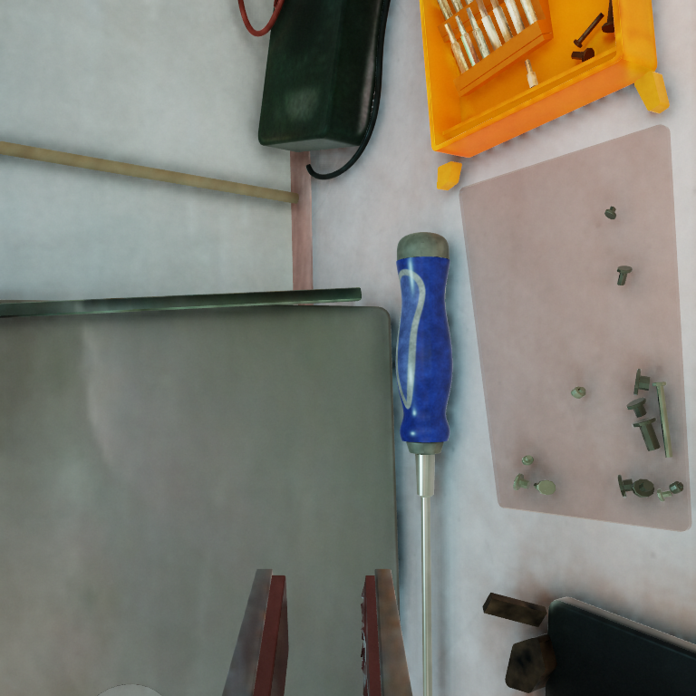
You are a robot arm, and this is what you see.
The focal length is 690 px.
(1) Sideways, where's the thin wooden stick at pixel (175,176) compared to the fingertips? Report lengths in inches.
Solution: left: 3.4 inches
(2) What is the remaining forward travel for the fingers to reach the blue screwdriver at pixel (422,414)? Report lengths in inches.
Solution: about 5.3 inches
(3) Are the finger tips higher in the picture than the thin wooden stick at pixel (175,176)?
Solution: no
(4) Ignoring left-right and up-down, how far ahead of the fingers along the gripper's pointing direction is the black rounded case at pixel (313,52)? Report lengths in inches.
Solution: about 10.1 inches
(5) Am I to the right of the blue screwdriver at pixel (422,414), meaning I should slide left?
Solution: no
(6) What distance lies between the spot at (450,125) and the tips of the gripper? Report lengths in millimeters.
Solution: about 209 millimeters
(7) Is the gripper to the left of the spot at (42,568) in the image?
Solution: no
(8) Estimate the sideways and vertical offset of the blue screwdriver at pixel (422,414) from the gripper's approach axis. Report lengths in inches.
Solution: right: 1.4 inches, down: 0.7 inches
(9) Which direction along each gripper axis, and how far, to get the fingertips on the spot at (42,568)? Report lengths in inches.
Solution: left: 4.8 inches, down: 3.0 inches, forward: 4.4 inches
